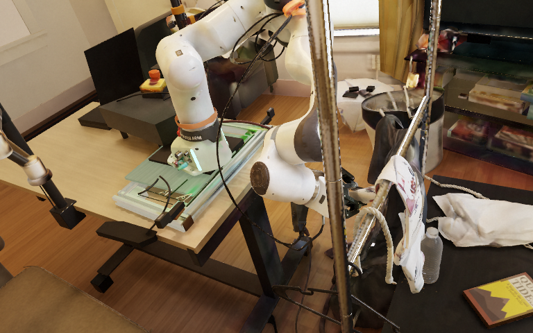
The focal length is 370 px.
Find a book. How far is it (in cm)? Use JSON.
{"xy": [518, 292], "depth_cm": 98.9}
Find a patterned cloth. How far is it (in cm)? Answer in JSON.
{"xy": [414, 258], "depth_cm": 94.4}
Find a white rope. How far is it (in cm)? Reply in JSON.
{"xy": [381, 218], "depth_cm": 75.8}
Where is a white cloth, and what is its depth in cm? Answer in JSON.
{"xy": [482, 215], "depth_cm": 117.4}
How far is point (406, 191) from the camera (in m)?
0.84
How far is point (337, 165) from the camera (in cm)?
51.1
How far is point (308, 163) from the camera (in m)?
2.40
